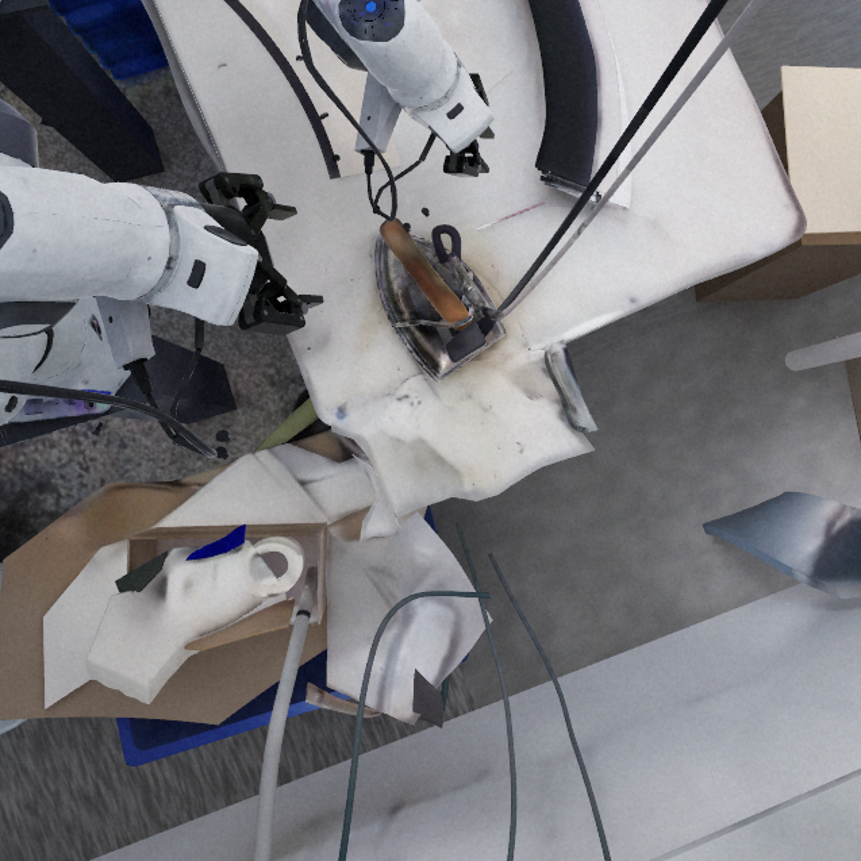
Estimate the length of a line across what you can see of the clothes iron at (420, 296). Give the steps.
Actual span ≈ 14.5 cm
Endpoints: (386, 315), (471, 269)
Span in pixels = √((471 - 386)² + (315 - 269)²) = 97 px
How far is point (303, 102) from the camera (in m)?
1.230
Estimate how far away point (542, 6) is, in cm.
123.3
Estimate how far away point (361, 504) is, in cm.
148.5
